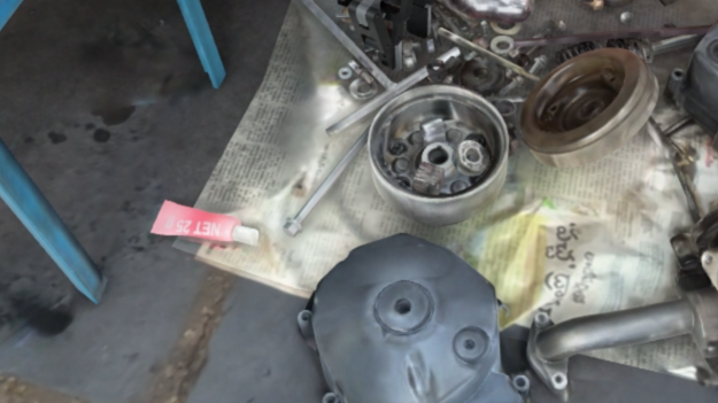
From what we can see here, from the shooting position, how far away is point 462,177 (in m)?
0.695

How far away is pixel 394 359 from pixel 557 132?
0.785 feet

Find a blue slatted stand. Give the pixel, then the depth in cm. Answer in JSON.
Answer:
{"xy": [4, 172], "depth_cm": 54.0}

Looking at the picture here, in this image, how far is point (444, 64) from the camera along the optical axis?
765mm

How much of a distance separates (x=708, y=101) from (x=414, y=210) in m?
0.267

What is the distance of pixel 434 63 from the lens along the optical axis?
769 mm

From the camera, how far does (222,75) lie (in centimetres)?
80.4

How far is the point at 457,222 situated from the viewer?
675mm

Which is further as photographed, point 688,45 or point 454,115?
point 688,45

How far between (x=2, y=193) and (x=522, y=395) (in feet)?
1.236

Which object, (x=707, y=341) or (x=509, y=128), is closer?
(x=707, y=341)

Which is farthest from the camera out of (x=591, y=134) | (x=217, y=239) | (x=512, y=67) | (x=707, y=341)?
(x=512, y=67)

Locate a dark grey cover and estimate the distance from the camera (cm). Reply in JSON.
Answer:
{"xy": [431, 317], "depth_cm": 60.4}

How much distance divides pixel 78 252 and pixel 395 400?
0.262 m

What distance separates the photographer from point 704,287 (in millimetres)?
609

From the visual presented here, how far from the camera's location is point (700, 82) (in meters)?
0.710

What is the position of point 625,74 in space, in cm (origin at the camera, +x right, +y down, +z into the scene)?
(20.7, -9.9, 66.7)

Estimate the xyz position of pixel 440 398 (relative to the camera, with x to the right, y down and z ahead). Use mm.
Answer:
(54, 131, 580)

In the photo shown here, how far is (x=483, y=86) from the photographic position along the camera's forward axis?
2.495 ft

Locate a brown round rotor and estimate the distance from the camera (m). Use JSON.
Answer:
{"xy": [586, 87], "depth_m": 0.720}
